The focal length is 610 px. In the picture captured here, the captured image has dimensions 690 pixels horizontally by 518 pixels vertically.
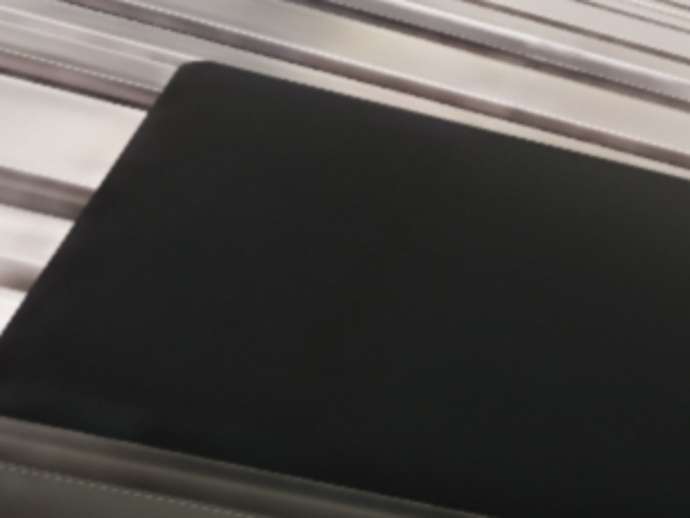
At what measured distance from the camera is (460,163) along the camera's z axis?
0.488ft

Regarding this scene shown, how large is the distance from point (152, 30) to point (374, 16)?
7.8 centimetres

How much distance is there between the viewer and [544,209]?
0.142 m

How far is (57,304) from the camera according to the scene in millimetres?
98

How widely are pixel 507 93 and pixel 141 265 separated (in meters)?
0.129

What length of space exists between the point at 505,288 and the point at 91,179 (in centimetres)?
8.5

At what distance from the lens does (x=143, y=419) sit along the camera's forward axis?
0.287ft

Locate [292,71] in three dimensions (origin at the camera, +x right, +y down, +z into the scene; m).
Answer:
(-0.014, -0.053, 0.169)

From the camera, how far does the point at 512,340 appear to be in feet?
0.365

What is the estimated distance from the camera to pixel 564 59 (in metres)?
0.215

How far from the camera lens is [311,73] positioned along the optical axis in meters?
0.170

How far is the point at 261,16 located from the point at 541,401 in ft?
0.472

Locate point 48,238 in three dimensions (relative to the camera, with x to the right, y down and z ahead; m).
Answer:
(-0.052, -0.004, 0.110)

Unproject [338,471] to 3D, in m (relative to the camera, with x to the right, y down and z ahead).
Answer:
(-0.001, 0.030, 0.088)

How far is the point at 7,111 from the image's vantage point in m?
0.132

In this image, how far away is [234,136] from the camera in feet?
0.452

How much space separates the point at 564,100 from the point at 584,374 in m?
0.113
